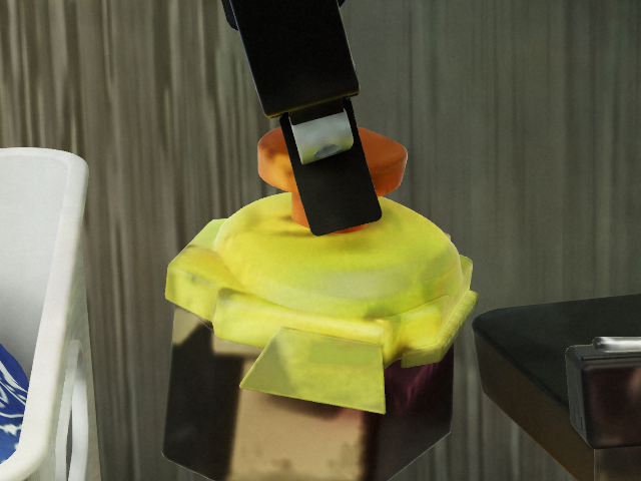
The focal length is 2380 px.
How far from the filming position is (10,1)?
3.254ft

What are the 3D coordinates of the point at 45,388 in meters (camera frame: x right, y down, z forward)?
(-0.066, 0.035, 0.569)

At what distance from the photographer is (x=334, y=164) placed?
67.5 centimetres

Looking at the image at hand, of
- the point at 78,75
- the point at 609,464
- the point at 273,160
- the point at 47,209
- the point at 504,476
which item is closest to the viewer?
the point at 609,464

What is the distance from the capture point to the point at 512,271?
104.2 centimetres

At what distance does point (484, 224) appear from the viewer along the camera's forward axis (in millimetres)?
1035

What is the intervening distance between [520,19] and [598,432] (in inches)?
15.82

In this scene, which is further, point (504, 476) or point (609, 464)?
point (504, 476)

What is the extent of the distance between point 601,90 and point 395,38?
0.09 m

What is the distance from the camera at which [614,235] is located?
3.414ft

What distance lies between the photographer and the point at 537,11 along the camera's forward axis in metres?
1.01

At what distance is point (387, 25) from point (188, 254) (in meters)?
0.32

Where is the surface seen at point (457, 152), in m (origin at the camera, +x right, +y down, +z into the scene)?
(0.059, -0.038, 1.025)

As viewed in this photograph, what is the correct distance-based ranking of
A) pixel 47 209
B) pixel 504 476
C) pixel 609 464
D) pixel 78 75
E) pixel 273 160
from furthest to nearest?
pixel 504 476 > pixel 78 75 > pixel 47 209 > pixel 273 160 > pixel 609 464

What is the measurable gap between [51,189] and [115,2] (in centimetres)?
22.7

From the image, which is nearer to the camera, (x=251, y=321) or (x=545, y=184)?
(x=251, y=321)

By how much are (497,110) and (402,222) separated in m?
0.32

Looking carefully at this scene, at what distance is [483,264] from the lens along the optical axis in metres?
1.04

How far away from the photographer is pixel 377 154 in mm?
691

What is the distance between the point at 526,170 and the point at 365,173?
361mm

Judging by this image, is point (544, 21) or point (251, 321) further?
point (544, 21)

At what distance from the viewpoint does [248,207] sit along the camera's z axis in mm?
720

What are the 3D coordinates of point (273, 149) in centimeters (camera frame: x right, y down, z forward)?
(-1.4, -2.6, 69.2)
